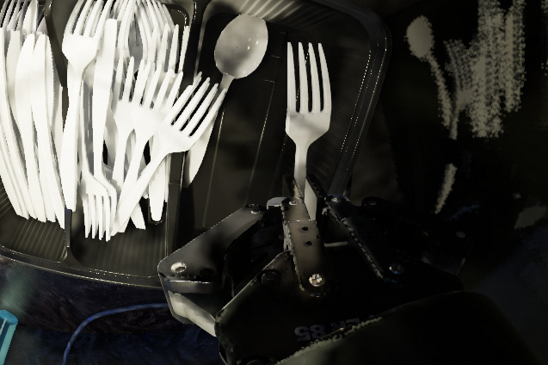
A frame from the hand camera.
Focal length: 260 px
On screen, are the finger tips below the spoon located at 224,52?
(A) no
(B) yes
B
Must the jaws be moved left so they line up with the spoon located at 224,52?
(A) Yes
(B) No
A
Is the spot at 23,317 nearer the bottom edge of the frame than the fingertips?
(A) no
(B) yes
B
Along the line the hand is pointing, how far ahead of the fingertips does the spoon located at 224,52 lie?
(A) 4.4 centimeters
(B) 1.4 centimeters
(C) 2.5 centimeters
A
